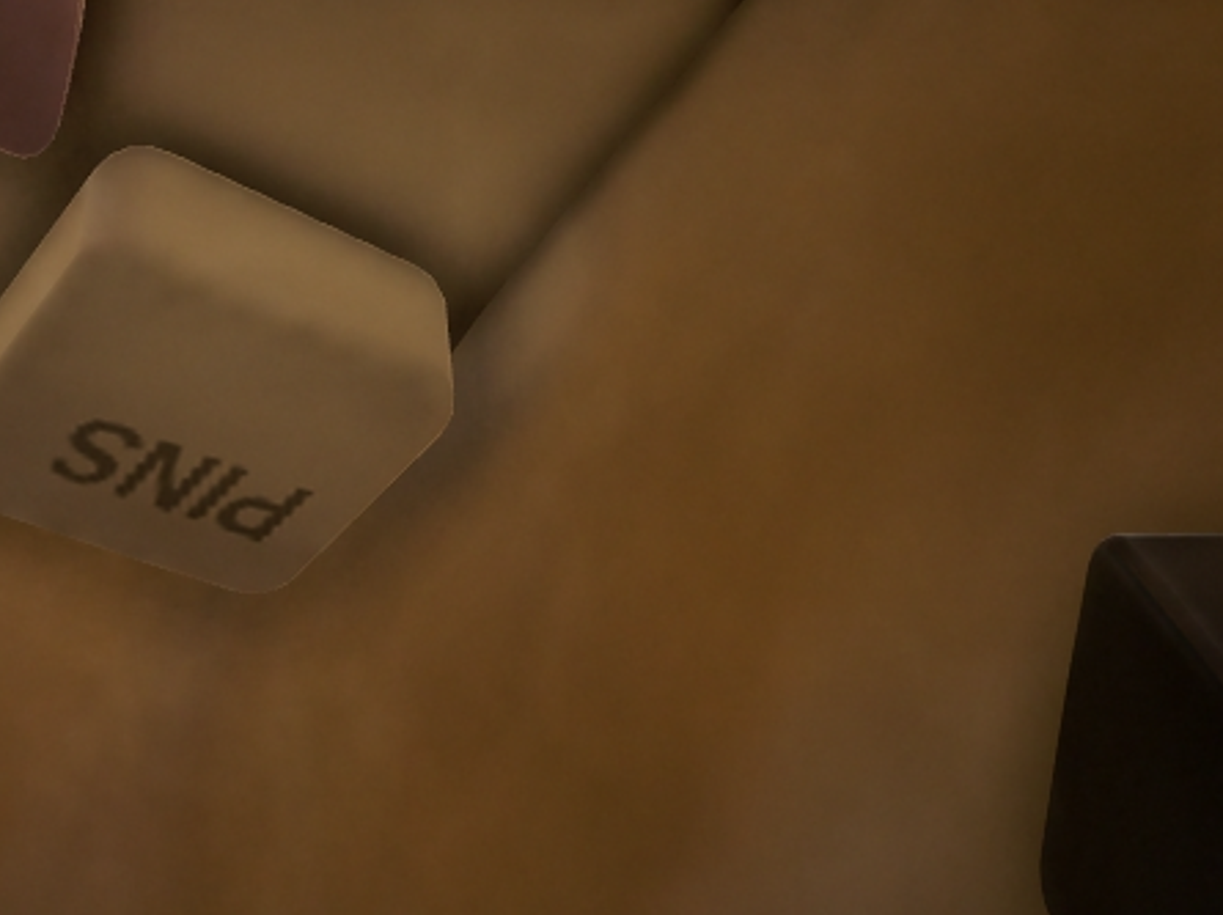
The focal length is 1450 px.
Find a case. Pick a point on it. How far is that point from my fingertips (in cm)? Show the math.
Where the fingertips would meet: at (456, 670), depth ≈ 7.4 cm
Case: at (177, 336), depth ≈ 13.7 cm
Ahead = object depth - fingertip depth = 13.7 - 7.4 = 6.3 cm
Right of the fingertips ≈ -3.0 cm
Down from the fingertips ≈ -2.4 cm
Straight-line distance = sqrt(ahead^2 + right^2 + down^2) = sqrt(6.3^2 + (-3.0)^2 + (-2.4)^2) = 7.4 cm
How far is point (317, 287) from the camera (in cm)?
14.3
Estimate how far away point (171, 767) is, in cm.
16.4
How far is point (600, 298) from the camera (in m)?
0.148
